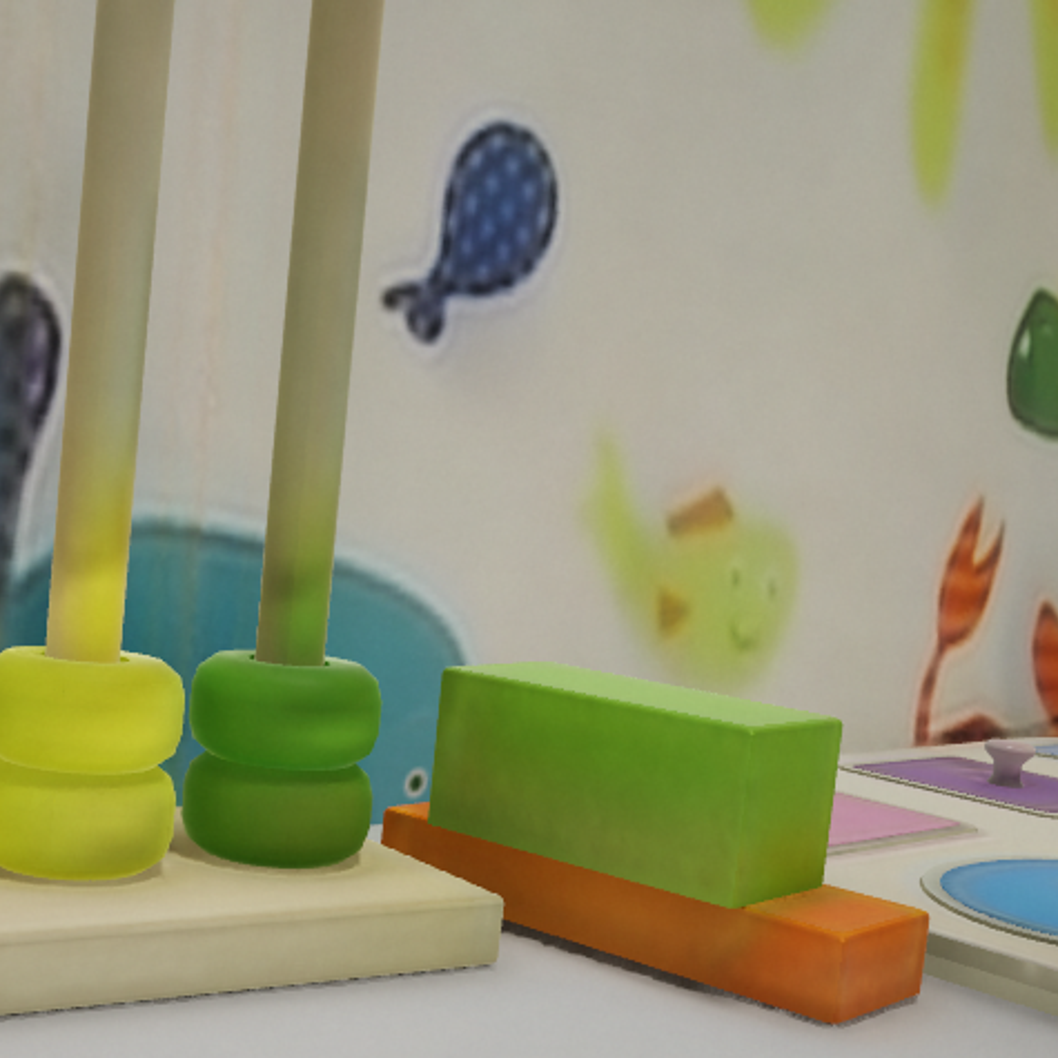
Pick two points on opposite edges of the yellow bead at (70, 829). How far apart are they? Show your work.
Real span ≈ 1.5 cm
Edge pixels: (67, 879), (74, 773)
Span in the image = √((74 − 67)² + (879 − 773)²) = 106 px
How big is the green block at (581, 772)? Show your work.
Real span ≈ 6.4 cm
Edge pixels: (434, 744), (830, 821)
Span in the image = √((830 − 434)² + (821 − 744)²) = 403 px
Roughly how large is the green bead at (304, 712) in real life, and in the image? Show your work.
Real span ≈ 2.9 cm
Edge pixels: (189, 703), (380, 719)
Span in the image = √((380 − 189)² + (719 − 703)²) = 192 px
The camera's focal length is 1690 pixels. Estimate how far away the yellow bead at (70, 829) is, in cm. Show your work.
Depth = focal length × real span ÷ span in the image = 1690 × 1.5 ÷ 106 = 23.9 cm
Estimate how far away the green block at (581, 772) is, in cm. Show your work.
Depth = focal length × real span ÷ span in the image = 1690 × 6.4 ÷ 403 = 26.8 cm
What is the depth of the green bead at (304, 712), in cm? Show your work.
Depth = focal length × real span ÷ span in the image = 1690 × 2.9 ÷ 192 = 25.5 cm
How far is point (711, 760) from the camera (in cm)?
24.6
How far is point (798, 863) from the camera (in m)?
0.256
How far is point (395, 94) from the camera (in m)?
0.323
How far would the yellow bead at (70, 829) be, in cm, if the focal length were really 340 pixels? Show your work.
Depth = focal length × real span ÷ span in the image = 340 × 1.5 ÷ 106 = 4.8 cm
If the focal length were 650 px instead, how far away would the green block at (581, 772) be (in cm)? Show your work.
Depth = focal length × real span ÷ span in the image = 650 × 6.4 ÷ 403 = 10.3 cm
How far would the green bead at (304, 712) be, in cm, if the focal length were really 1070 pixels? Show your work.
Depth = focal length × real span ÷ span in the image = 1070 × 2.9 ÷ 192 = 16.2 cm
